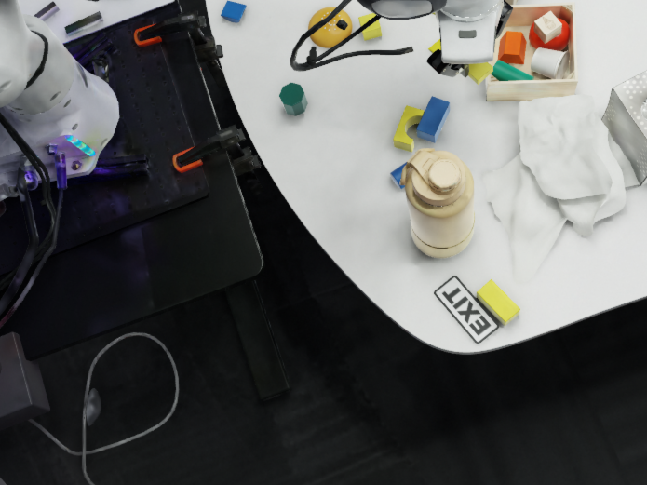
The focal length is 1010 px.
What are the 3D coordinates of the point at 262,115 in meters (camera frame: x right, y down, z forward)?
(-0.097, -0.203, 1.611)

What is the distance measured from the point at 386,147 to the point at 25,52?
2.080 feet

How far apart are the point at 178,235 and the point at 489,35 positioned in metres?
0.512

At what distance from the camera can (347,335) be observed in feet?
7.224

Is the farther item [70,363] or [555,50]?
[70,363]

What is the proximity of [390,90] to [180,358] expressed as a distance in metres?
0.917

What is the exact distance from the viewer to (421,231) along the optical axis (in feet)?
4.651

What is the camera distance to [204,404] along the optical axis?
7.218ft

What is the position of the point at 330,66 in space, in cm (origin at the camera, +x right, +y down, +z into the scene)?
(1.2, -28.3, 162.0)

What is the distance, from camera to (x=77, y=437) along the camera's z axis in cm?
221.6

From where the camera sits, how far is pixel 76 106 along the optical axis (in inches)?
52.42

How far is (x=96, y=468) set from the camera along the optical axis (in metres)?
2.191

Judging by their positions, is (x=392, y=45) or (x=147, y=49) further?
(x=392, y=45)

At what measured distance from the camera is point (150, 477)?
217.1 cm

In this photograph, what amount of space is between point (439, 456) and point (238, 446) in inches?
16.73

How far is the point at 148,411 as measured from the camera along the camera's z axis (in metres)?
2.212

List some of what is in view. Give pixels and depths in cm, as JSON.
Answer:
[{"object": "white napkin", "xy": [587, 186], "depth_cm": 144.4}, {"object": "tan water bottle", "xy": [452, 235], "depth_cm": 141.3}]
